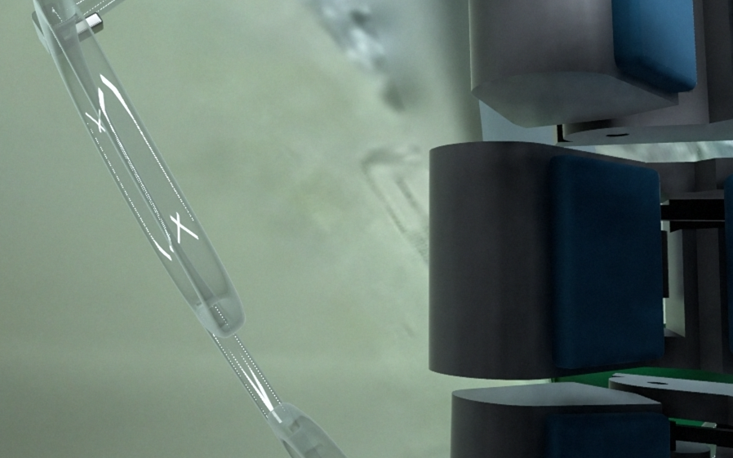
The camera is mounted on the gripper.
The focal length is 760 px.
**Given pixel (539, 33) and pixel (699, 104), return the one closer to the camera.**
Pixel (539, 33).

**Camera distance of pixel (572, 366)?**
79mm.

**Checking: how far is pixel (552, 321) from my camera right now?**
80mm.

